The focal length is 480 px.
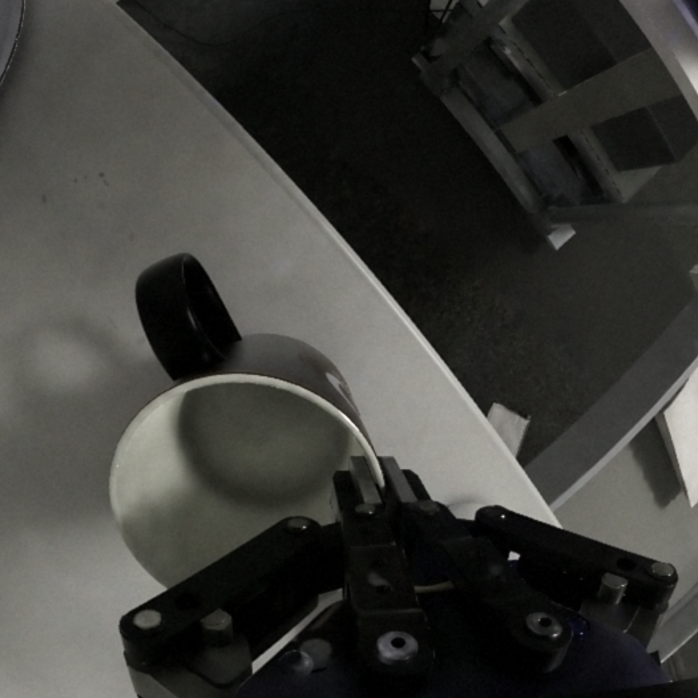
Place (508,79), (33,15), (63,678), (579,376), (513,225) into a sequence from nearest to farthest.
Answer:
(33,15), (63,678), (508,79), (513,225), (579,376)

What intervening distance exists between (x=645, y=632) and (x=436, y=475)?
0.226m

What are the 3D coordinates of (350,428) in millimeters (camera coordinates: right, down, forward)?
(1, 23, 137)

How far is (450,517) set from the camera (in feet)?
0.386

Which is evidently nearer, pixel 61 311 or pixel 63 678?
pixel 61 311

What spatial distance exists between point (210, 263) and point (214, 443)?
0.104m

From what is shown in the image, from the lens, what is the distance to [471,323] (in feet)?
4.011

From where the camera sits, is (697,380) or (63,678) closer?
(63,678)

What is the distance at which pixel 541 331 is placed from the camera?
1252mm

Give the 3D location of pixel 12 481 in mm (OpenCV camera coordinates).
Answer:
(-238, 96, 270)

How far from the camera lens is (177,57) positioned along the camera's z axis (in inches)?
38.96

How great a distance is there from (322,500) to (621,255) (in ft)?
4.460

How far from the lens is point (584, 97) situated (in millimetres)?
658

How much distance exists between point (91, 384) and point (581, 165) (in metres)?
1.038

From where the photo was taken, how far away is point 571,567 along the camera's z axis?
9.8cm

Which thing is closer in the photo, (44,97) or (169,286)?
(169,286)

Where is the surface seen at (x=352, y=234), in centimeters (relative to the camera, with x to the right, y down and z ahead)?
(1.2, -27.9, 114.0)

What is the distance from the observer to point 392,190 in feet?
3.701

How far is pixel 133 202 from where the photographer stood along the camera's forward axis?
0.802 ft

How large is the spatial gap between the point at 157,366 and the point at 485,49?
97.1 cm

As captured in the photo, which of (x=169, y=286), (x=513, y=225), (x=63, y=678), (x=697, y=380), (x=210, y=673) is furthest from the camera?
(x=513, y=225)

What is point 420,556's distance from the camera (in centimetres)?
10.9

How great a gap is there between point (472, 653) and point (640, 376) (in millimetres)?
563
